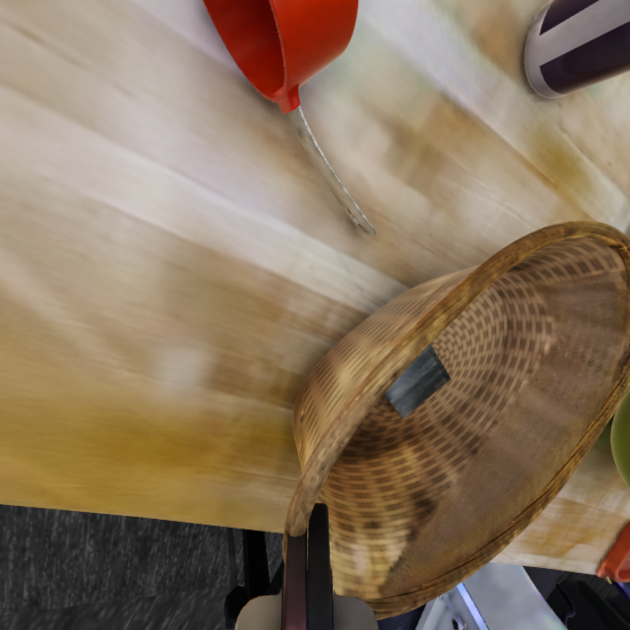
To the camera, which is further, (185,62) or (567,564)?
(567,564)

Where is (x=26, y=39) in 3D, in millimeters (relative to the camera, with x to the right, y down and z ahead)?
(-111, -105, 113)

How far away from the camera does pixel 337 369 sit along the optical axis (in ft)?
0.476

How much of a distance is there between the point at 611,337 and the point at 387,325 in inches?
5.94

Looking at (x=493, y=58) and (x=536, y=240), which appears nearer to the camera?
(x=536, y=240)

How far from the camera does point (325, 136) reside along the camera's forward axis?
0.497ft

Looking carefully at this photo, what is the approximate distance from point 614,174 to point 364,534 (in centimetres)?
29.2

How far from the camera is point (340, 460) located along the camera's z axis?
0.190 m

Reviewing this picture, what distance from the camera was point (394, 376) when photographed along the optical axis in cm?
9.6

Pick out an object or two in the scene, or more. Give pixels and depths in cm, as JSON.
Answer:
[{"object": "small red pot", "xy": [272, 36], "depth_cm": 13.2}]

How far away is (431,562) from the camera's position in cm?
15.4

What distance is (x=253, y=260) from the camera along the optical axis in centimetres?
16.0

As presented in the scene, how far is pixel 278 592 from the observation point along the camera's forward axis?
395 mm

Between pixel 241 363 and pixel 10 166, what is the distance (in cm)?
13.3

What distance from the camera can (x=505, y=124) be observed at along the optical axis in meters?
0.177

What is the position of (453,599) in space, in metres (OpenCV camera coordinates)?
(0.200, 0.411, 0.425)

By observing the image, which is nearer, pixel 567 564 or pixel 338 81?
pixel 338 81

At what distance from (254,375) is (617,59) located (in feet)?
0.787
